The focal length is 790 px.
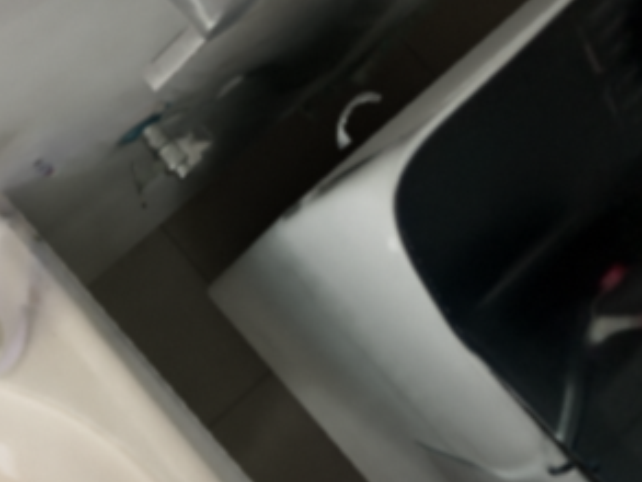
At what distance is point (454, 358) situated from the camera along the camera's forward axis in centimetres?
55.7

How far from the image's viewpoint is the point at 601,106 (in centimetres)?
55.5

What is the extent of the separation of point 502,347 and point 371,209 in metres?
0.129

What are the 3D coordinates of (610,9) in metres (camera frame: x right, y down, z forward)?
(0.186, -0.152, 0.550)

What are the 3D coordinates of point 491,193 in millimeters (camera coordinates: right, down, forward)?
(107, -31, 531)

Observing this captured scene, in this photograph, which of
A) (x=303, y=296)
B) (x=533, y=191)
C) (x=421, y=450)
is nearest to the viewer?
(x=533, y=191)

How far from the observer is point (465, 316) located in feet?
1.778

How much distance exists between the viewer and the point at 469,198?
0.525 m

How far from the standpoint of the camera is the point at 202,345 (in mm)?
1427

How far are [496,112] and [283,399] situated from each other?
100.8cm

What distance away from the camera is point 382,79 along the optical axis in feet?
5.148

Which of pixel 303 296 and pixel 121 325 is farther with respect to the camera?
pixel 121 325

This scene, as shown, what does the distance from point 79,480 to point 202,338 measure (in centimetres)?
80.0

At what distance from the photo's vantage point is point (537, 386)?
1.809ft

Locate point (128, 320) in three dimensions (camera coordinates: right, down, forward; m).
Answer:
(-0.347, 0.145, 1.403)

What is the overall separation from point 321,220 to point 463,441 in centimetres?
22.6

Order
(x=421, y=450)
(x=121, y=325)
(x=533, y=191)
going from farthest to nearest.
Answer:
(x=121, y=325) → (x=421, y=450) → (x=533, y=191)

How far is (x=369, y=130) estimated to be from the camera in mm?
1549

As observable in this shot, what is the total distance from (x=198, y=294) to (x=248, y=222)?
0.164 meters

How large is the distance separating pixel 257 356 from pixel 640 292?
94.8 cm

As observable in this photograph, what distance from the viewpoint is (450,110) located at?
0.511m
